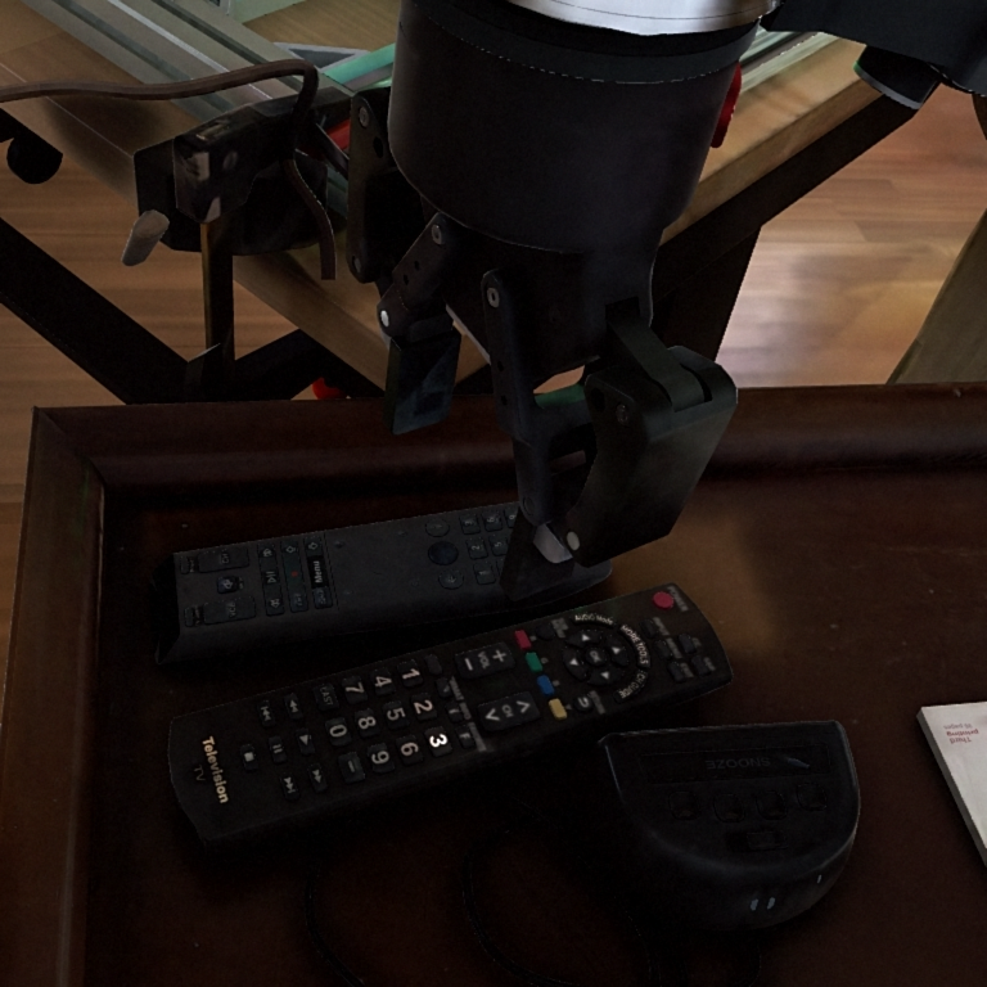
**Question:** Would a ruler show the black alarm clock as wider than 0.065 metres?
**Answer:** Yes.

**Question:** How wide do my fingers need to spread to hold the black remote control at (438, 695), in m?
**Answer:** 0.050 metres.

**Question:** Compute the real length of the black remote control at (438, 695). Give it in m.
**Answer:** 0.212 metres.

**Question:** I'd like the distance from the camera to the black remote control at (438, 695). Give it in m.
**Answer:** 0.456 metres.

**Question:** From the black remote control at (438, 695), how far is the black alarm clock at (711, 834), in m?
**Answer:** 0.108 metres.

